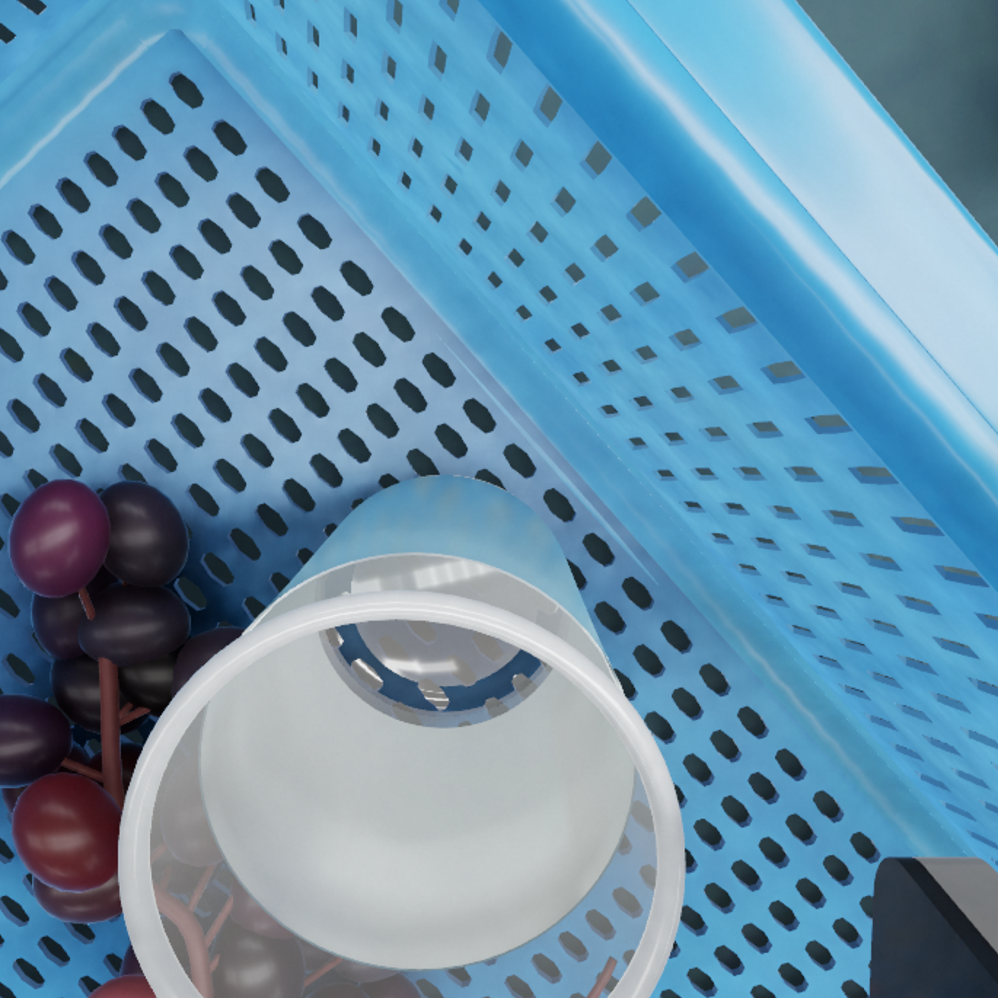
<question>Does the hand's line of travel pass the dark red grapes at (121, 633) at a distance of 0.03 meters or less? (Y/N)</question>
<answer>N</answer>
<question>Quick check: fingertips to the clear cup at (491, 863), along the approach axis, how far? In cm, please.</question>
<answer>About 5.3 centimeters</answer>
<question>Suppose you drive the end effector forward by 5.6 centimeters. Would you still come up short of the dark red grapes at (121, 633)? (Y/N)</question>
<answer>Y</answer>
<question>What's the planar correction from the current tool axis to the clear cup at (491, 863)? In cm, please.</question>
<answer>0.9 centimeters right, then 2.3 centimeters down</answer>
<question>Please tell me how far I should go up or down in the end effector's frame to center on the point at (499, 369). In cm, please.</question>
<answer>4.5 centimeters up</answer>
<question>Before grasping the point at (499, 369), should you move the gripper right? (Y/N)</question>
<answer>Y</answer>
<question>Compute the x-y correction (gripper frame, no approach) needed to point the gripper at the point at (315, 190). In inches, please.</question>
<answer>1.0 inches left, then 3.1 inches up</answer>
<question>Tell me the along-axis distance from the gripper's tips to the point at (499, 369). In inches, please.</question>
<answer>About 4.4 inches</answer>
